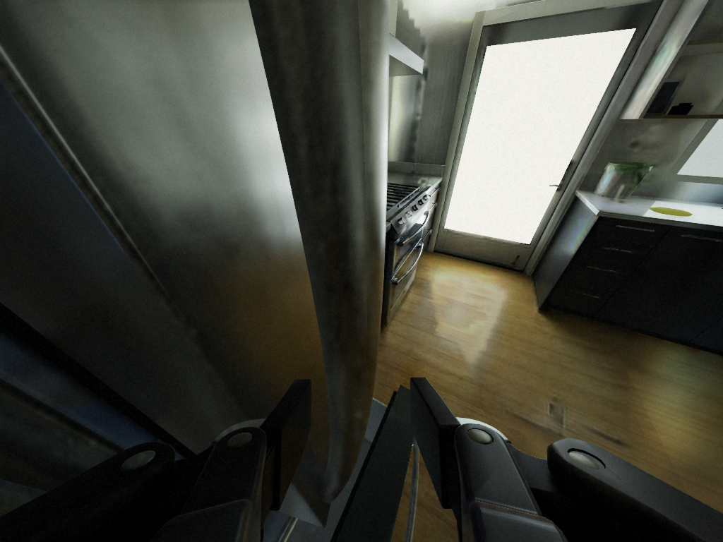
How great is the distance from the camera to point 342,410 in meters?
0.116

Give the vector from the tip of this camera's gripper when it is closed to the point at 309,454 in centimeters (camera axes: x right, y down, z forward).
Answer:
(-5.2, 12.7, 11.9)

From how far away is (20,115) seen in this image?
41mm

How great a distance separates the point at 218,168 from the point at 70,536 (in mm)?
91

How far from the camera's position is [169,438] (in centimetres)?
32.0

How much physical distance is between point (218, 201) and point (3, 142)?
4.1 centimetres

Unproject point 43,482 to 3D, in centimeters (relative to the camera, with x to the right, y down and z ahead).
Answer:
(-19.4, 12.9, 13.2)

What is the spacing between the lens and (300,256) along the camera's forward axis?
15.1 centimetres

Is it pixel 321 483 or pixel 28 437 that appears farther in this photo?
pixel 321 483

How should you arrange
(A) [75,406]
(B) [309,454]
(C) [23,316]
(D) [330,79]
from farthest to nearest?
(B) [309,454]
(A) [75,406]
(C) [23,316]
(D) [330,79]

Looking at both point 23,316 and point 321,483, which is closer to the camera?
point 23,316

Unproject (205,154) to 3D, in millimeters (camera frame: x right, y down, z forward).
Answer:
(-53, -39, 73)

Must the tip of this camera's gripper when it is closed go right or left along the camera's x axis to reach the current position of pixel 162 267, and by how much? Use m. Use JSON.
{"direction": "left", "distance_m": 0.059}

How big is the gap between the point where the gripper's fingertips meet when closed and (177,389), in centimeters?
9.6

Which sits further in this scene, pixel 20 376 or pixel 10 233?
pixel 20 376

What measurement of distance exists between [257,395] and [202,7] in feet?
0.518

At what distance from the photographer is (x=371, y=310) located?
7.6 centimetres

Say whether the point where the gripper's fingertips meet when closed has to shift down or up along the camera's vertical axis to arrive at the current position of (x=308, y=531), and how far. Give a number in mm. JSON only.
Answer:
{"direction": "down", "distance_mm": 886}

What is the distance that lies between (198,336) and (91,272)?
0.035 metres

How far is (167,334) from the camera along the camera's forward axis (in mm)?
78

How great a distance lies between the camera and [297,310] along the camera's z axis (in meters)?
0.155

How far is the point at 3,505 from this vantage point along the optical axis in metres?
0.085

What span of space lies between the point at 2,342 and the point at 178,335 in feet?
0.599

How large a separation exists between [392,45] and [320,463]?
150.8 centimetres

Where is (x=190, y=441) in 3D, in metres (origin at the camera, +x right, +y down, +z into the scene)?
(-0.144, 0.144, 0.183)

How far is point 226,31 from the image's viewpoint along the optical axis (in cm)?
7.6

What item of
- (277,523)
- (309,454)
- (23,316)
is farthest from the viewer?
(277,523)
